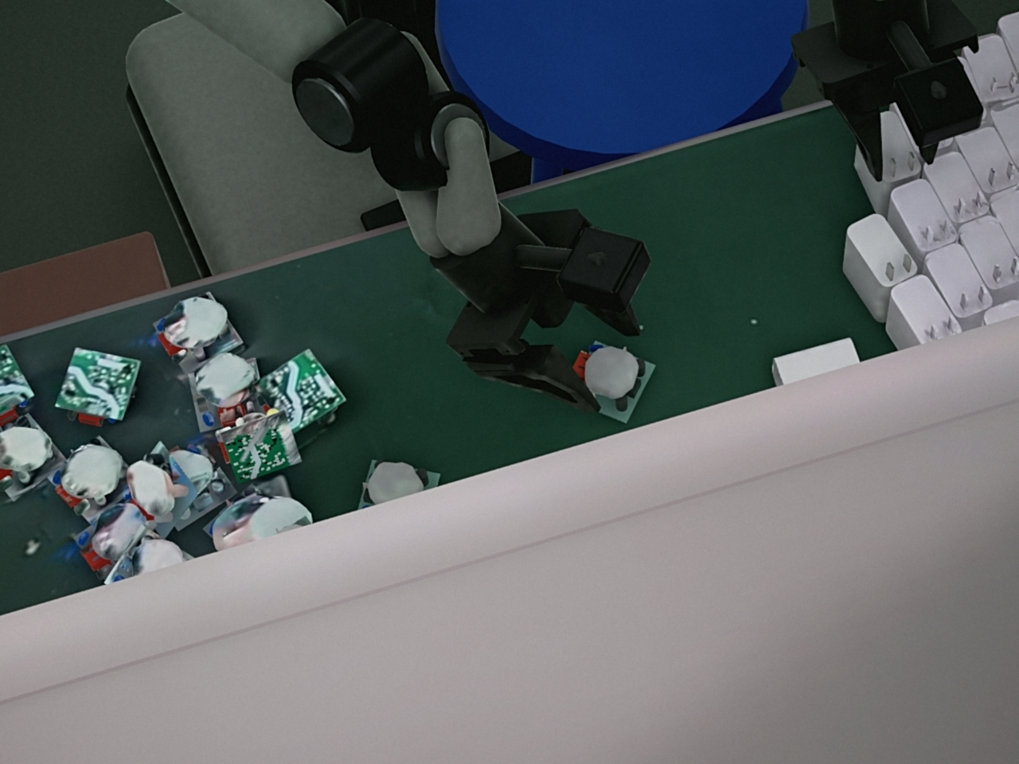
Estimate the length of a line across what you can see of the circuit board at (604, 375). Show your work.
Actual size ≈ 4.6 cm
Opposite edges: (576, 361), (640, 394)
Size in pixels = √((640 - 576)² + (394 - 361)²) = 72 px
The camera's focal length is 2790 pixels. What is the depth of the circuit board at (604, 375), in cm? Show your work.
Depth = focal length · actual size / size in pixels = 2790 · 4.6 / 72 = 178.2 cm
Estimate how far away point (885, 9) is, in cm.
168.1
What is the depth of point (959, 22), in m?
1.72
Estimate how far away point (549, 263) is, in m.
1.67
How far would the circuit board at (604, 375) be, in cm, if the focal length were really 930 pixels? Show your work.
Depth = focal length · actual size / size in pixels = 930 · 4.6 / 72 = 59.4 cm
